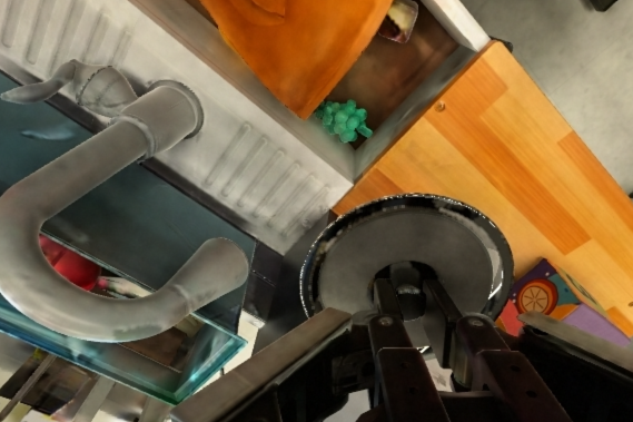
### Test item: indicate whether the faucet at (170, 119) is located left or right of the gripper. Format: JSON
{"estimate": "left"}

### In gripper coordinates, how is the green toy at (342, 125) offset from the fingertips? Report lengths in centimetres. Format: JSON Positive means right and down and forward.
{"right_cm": -3.0, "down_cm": -7.8, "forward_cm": 24.2}

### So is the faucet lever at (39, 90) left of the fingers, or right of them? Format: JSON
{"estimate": "left"}

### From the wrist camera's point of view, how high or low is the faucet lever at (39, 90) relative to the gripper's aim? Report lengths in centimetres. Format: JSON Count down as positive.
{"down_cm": -9.6}

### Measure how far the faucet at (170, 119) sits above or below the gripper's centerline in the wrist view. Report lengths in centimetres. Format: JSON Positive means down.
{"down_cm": -8.1}

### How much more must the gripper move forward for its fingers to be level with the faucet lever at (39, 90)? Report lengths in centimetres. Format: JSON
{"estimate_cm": 8.1}

